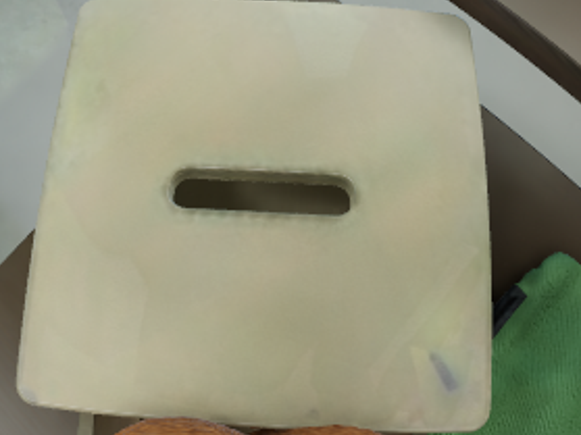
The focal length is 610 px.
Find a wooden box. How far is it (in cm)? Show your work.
Location: (355, 265)
Opposite edges: (35, 233), (488, 239)
Apparent size = √((488 - 35)² + (239 - 233)²) = 453 px
Actual size ≈ 14.7 cm
Distance from the camera = focal length × actual size / apparent size = 610 × 14.7 / 453 = 19.8 cm
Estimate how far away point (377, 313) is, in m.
0.180
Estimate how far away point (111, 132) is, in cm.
20.0
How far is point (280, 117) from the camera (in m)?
0.199
